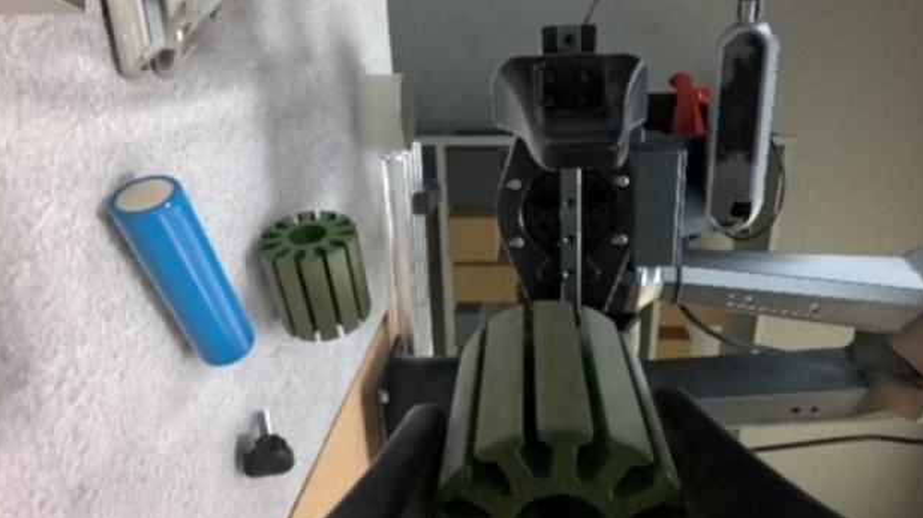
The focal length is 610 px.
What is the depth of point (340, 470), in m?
0.38
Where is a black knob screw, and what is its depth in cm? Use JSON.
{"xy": [280, 460], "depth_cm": 23.4}
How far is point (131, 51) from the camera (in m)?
0.16
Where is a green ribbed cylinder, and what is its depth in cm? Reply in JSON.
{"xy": [579, 454], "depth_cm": 9.6}
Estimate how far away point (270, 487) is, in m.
0.27
